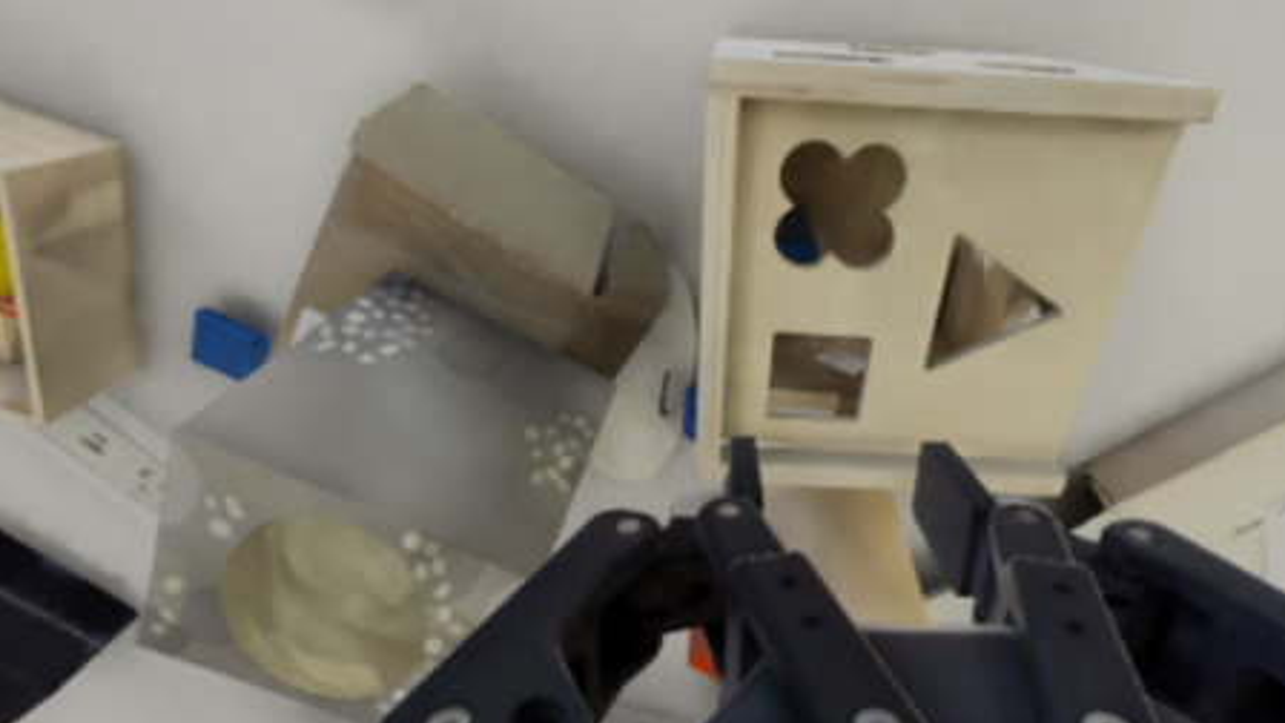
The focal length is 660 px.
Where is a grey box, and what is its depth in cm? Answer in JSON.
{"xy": [314, 578], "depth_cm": 21.1}
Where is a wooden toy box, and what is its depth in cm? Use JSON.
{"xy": [927, 294], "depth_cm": 21.7}
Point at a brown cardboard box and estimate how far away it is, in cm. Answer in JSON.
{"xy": [385, 210], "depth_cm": 27.9}
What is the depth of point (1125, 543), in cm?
11.6
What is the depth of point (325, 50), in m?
0.293
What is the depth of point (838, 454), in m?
0.248
